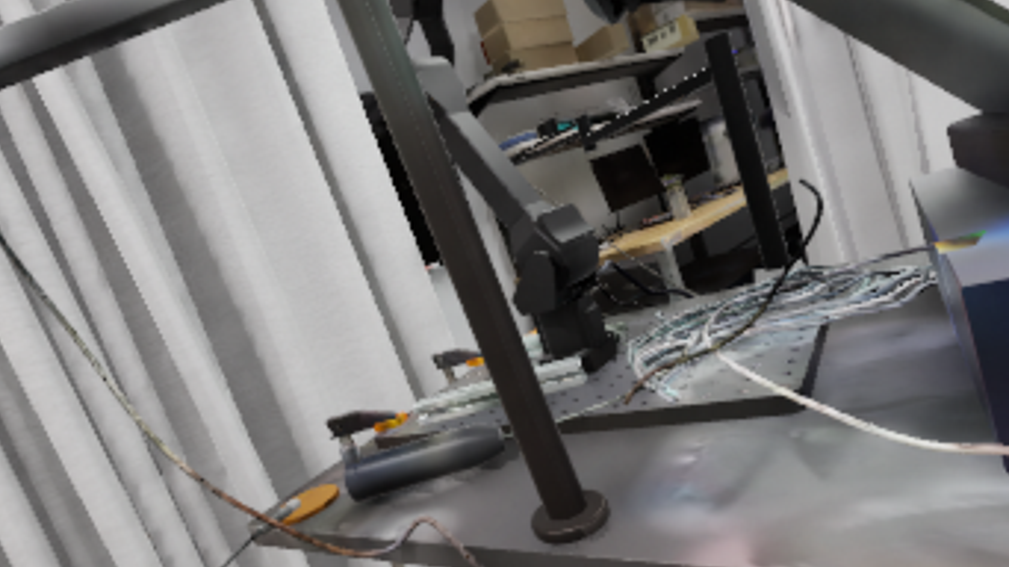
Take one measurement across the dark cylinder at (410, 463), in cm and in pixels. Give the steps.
Actual span ≈ 15.0 cm
Edges: (342, 474), (503, 450)
Span in pixels = sqrt((503 - 342)^2 + (474 - 450)^2) = 163 px
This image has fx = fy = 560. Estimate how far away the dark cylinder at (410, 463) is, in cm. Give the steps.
Depth = focal length * actual span / span in pixels = 560 * 15.0 / 163 = 51.5 cm
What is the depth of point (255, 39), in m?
1.149
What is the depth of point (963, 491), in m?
0.259
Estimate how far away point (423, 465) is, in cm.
49.7
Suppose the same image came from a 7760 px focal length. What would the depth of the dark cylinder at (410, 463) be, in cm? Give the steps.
Depth = focal length * actual span / span in pixels = 7760 * 15.0 / 163 = 714.1 cm
